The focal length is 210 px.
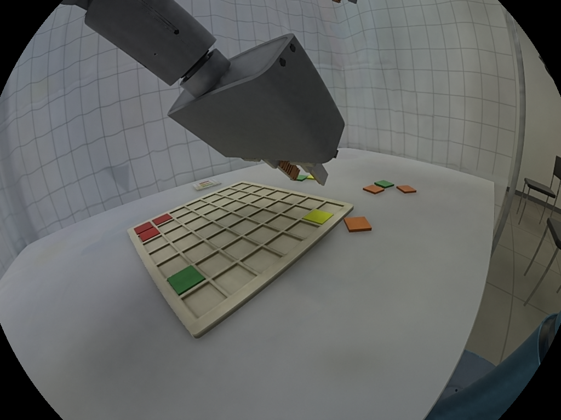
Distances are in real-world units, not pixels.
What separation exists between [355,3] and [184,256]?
1.487ft

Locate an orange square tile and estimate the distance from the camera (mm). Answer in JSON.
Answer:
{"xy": [360, 223], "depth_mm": 206}

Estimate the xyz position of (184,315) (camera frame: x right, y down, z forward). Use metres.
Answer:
(-0.063, 0.070, 0.115)

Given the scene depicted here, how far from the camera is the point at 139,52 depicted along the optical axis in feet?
0.254

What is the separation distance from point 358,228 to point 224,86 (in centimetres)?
17.2

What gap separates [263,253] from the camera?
0.179 metres

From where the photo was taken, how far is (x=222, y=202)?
0.968ft

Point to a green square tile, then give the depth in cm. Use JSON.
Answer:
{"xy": [179, 285], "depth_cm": 14.0}

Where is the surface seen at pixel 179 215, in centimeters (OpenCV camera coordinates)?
(-14.1, 0.7, 26.8)

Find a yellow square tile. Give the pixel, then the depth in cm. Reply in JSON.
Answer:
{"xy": [319, 215], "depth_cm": 22.5}

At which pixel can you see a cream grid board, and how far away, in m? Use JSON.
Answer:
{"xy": [232, 218], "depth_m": 0.246}

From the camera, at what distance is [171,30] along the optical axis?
0.075 metres

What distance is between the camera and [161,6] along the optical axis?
62 mm

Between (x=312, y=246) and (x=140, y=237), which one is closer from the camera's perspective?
(x=312, y=246)

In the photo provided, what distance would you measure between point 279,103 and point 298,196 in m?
0.196

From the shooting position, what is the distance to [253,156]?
189mm

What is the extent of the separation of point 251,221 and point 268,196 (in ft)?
0.246

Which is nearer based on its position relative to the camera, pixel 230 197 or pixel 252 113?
pixel 252 113

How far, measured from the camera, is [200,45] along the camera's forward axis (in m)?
0.091

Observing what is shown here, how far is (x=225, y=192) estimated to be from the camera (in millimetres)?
333

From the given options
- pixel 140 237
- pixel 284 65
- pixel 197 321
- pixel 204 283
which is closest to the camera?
pixel 284 65
